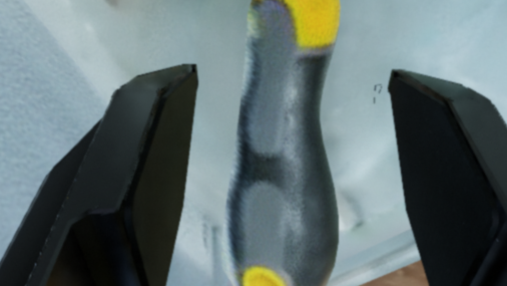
Robot, how far forward along the approach axis is the spot at pixel <223, 96> from your fingertips? Measure in m.
Close to 0.021m.
Relative to the gripper, is the spot at pixel <223, 96> on the left?
yes
